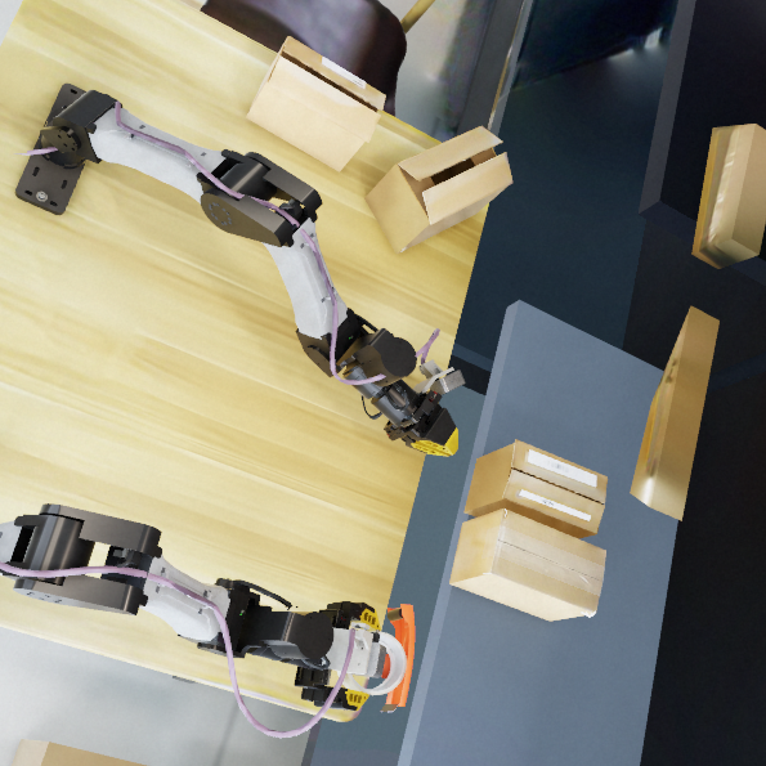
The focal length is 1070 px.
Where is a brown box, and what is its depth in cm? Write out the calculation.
Pixel: (550, 567)
Edges: (458, 539), (600, 592)
Apparent span = sqrt((600 - 458)**2 + (592 - 539)**2) = 152 px
Physical span ~ 23.3 cm
Distance = focal length * physical span / apparent span = 1070 * 23.3 / 152 = 164.0 cm
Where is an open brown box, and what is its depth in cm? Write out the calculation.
Pixel: (403, 214)
Edges: (376, 219), (507, 153)
Apparent span = sqrt((507 - 376)**2 + (219 - 153)**2) = 147 px
Physical span ~ 24.1 cm
Distance = focal length * physical span / apparent span = 1070 * 24.1 / 147 = 175.4 cm
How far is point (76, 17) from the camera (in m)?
1.607
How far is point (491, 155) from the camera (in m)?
1.775
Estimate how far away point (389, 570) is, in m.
1.653
